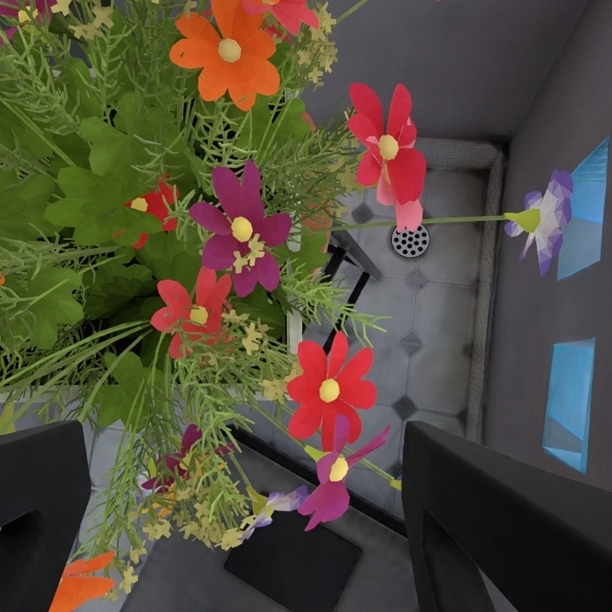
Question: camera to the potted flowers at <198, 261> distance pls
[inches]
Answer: 9.1 inches

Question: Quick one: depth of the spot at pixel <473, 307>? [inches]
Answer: 42.0 inches

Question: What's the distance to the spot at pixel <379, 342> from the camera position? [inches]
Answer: 42.8 inches

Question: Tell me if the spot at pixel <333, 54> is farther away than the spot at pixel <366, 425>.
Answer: no

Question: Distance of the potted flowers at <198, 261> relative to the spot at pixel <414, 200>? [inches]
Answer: 4.6 inches

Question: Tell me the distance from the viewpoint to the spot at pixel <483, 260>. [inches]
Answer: 41.5 inches

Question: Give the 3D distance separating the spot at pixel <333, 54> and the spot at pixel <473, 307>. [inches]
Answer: 36.6 inches

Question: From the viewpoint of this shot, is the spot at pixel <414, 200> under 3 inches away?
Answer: no

